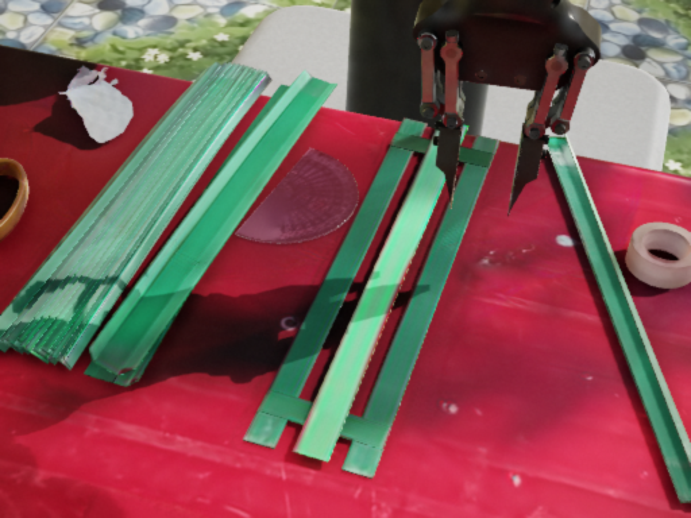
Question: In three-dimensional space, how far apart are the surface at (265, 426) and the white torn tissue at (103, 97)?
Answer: 30.4 centimeters.

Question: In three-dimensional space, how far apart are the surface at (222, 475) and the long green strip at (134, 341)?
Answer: 10.1 centimeters.

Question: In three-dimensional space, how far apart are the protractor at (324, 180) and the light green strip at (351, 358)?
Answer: 16.0 centimeters.

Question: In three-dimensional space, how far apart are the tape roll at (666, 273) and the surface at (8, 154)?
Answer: 41.9 centimeters.

